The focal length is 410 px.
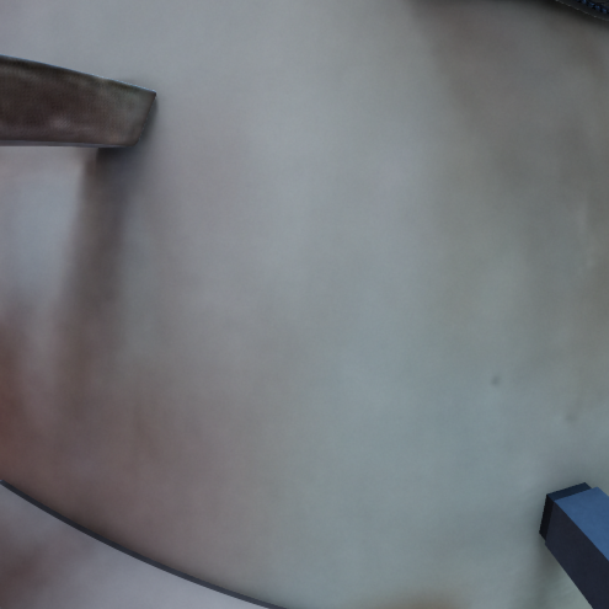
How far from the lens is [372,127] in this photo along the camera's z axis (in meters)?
0.21

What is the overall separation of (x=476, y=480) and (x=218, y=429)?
0.17m

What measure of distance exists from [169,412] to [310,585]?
6.41 inches

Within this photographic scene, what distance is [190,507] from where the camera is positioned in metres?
0.24

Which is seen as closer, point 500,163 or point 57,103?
point 57,103

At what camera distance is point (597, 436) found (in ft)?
0.78

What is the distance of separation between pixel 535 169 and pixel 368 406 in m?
0.18

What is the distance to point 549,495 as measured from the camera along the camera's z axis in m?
0.24

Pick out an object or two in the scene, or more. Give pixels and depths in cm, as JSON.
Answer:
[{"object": "brown wooden furniture", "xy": [73, 108], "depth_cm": 15.5}]

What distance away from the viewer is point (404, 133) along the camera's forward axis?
21.3 centimetres

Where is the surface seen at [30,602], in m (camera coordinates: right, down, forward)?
(-0.161, 0.167, 0.155)

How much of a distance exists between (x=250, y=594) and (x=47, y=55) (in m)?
0.40

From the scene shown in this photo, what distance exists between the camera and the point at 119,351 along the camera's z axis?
0.22 meters

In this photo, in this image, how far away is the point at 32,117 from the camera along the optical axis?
13.5 centimetres

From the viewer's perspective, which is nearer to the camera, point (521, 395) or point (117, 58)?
point (117, 58)

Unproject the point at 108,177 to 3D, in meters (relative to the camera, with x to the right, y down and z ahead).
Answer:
(-0.111, -0.075, 0.212)

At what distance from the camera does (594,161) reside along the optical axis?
0.705 ft
